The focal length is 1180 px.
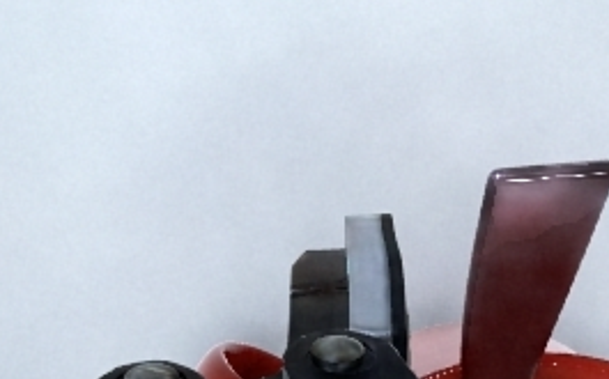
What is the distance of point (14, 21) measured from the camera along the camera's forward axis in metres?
0.275

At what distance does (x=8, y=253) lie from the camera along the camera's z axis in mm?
277

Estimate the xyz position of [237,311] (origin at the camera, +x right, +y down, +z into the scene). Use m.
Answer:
(-0.016, 0.029, 0.277)

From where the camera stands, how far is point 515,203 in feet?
0.466

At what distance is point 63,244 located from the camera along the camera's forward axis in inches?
10.91

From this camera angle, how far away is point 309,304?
0.467 ft

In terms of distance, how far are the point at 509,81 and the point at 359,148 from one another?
3.8cm

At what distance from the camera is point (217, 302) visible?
0.910 ft

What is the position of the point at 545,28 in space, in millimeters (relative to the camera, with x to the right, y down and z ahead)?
(55, -37, 273)

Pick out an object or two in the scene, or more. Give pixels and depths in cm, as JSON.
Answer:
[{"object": "small spoon", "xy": [522, 237], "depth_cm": 15.0}]

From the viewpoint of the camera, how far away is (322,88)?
27.5 centimetres

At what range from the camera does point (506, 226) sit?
14.7 cm
